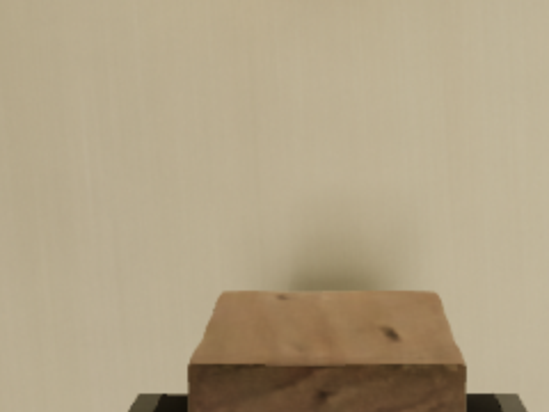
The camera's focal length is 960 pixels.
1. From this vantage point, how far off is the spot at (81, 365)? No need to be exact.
Roughly 33 centimeters
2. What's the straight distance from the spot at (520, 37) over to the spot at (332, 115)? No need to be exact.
Roughly 7 centimeters
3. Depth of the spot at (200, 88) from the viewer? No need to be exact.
Roughly 31 centimeters
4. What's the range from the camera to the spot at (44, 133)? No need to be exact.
Roughly 32 centimeters
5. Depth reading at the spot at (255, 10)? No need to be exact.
Roughly 31 centimeters
